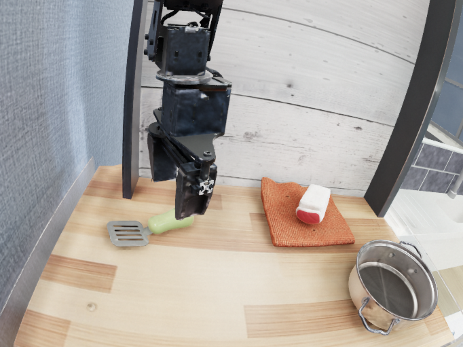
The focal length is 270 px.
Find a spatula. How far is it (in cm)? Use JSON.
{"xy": [159, 225], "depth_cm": 24.6}
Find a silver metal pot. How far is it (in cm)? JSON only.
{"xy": [378, 292], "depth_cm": 21.5}
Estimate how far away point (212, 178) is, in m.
0.193
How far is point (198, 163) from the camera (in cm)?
18.3
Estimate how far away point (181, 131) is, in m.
0.193
